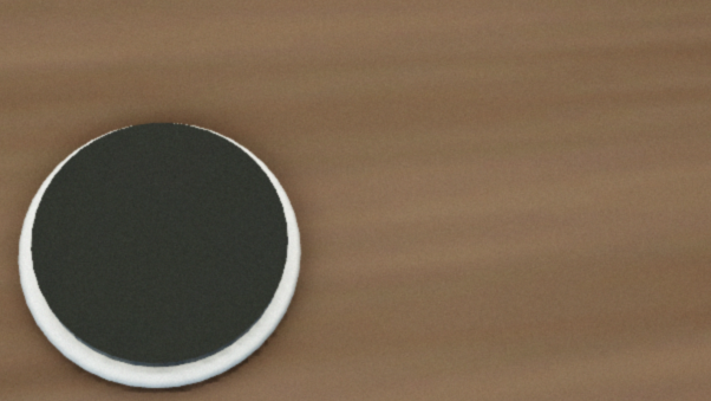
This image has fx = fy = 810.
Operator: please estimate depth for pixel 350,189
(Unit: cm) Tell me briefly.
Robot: 15.5 centimetres, roughly.
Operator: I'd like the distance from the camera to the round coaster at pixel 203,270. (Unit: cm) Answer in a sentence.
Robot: The camera is 13.5 centimetres from the round coaster at pixel 203,270.
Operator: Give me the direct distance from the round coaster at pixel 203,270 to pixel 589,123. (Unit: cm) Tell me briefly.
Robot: Straight line: 8.8 centimetres.
